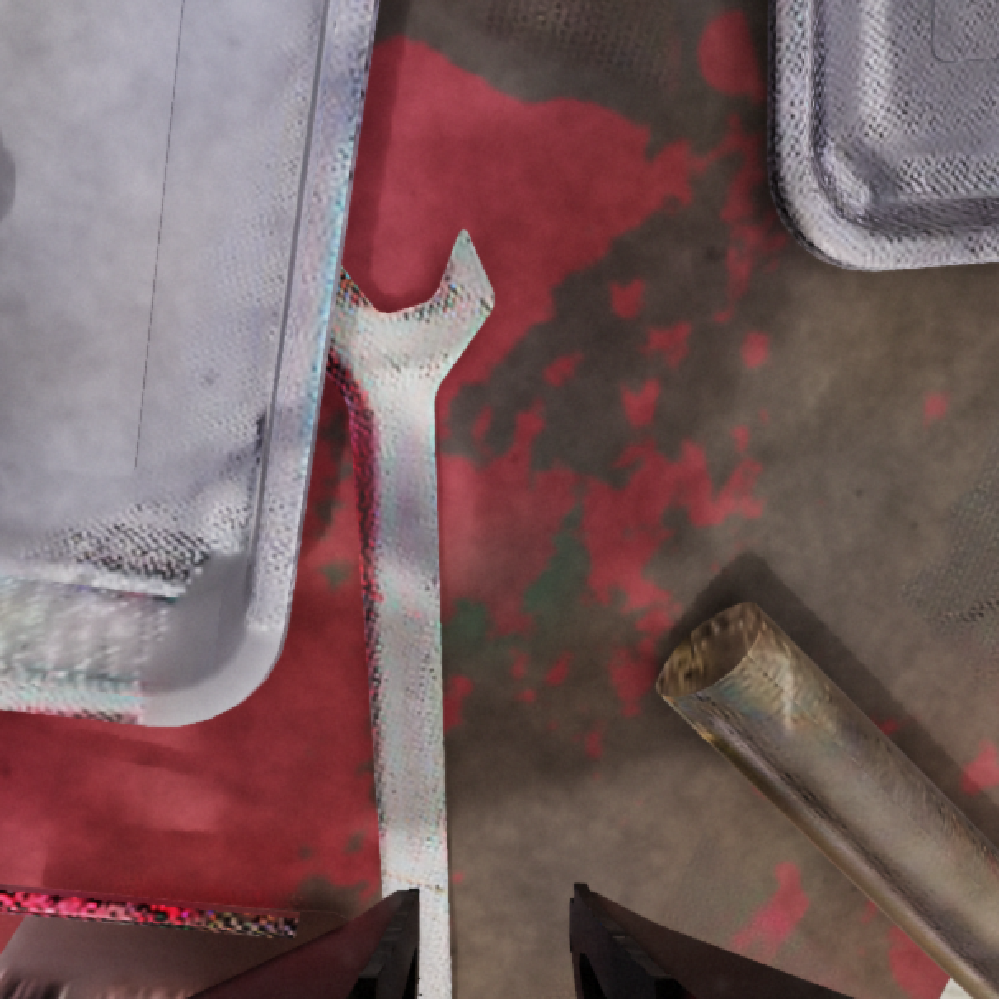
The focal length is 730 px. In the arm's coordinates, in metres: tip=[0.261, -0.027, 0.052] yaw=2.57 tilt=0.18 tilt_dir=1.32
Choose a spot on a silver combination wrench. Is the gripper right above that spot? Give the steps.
Silver combination wrench: pixel (412, 841)
Where the gripper would land: (467, 694)
Error right in the picture ≈ -0.019 m
Error up in the picture ≈ -0.049 m
Picture right, in the arm's axes = (cos(yaw), sin(yaw)) = (cos(2.57), sin(2.57)) = (-0.841, 0.541)
Picture up, in the arm's axes = (-sin(yaw), cos(yaw)) = (-0.541, -0.841)
Move = error right · picture right + error up · picture up = -0.019 · (-0.841, 0.541) + (-0.049) · (-0.541, -0.841) = (0.042, 0.031) m
Goal = tip + move = (0.261, -0.027) + (0.042, 0.031) = (0.303, 0.004) m
Length of the move = √(0.042² + 0.031²) = 0.052 m
Lined up (within 0.02 m)? 0.052 ≥ 0.02, so no
